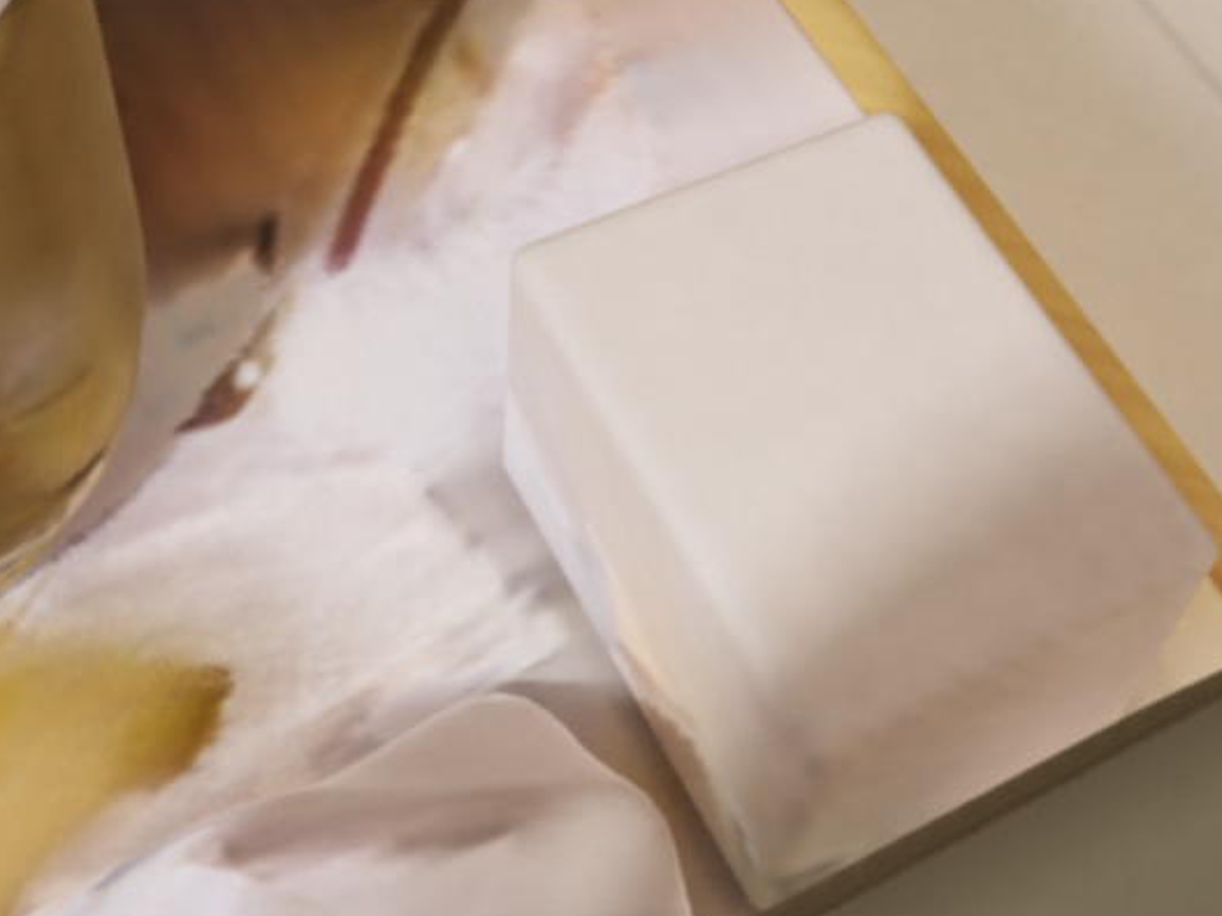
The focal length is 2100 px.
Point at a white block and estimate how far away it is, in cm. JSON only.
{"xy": [784, 413], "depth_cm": 43.2}
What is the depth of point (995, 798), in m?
0.198
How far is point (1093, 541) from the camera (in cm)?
42.3
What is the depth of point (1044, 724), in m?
0.457
